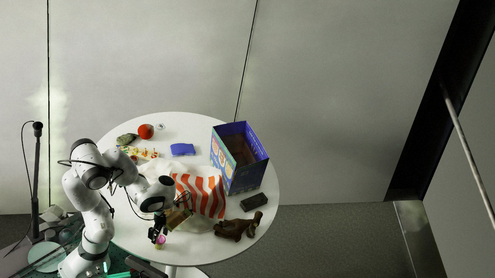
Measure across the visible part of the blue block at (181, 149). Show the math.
Physical size: about 11.5 cm
Opposite edges: (170, 150), (194, 148)
Size in the image = sqrt((194 - 170)^2 + (150 - 148)^2) = 24 px
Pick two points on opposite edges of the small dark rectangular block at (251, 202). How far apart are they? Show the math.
Physical size: about 13.0 cm
Opposite edges: (240, 207), (266, 196)
Size in the image = sqrt((266 - 240)^2 + (207 - 196)^2) = 28 px
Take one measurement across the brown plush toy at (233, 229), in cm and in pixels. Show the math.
Physical size: about 20.9 cm
Opposite edges: (214, 234), (259, 223)
Size in the image = sqrt((259 - 214)^2 + (234 - 223)^2) = 46 px
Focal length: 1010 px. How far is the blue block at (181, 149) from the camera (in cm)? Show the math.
Distance from the camera = focal length * physical size / size in the image = 1010 * 11.5 / 24 = 484.0 cm
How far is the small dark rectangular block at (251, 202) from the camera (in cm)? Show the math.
Distance from the camera = focal length * physical size / size in the image = 1010 * 13.0 / 28 = 468.9 cm
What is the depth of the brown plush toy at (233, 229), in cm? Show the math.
Distance from the camera = focal length * physical size / size in the image = 1010 * 20.9 / 46 = 458.9 cm
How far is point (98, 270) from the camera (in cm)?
425.2
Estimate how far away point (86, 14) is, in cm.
468.8
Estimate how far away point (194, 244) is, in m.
4.432
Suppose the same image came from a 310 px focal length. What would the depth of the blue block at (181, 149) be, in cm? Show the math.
Distance from the camera = focal length * physical size / size in the image = 310 * 11.5 / 24 = 148.5 cm
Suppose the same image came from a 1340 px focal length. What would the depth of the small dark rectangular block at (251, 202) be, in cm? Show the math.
Distance from the camera = focal length * physical size / size in the image = 1340 * 13.0 / 28 = 622.1 cm
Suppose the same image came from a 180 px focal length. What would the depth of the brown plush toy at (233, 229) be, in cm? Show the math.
Distance from the camera = focal length * physical size / size in the image = 180 * 20.9 / 46 = 81.8 cm
